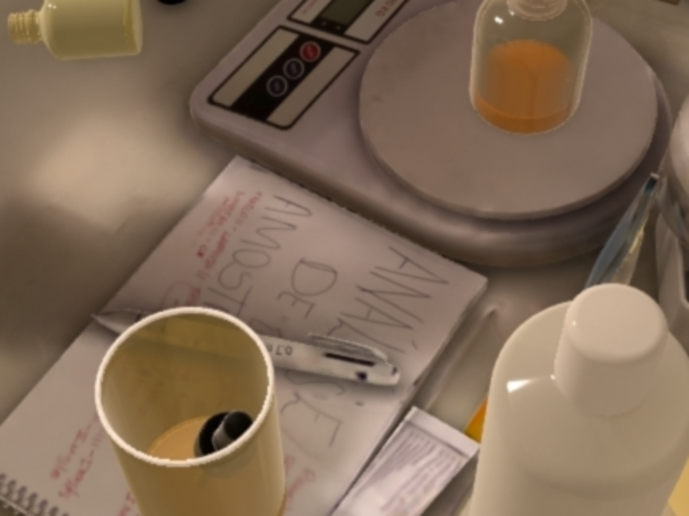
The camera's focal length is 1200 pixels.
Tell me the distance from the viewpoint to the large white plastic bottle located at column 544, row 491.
around 38.0 centimeters
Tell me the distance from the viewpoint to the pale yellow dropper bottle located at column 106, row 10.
around 66.5 centimeters
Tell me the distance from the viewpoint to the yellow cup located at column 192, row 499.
around 44.6 centimeters
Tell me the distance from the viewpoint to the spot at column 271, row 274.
around 59.2 centimeters
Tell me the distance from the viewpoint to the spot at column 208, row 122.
around 64.4 centimeters
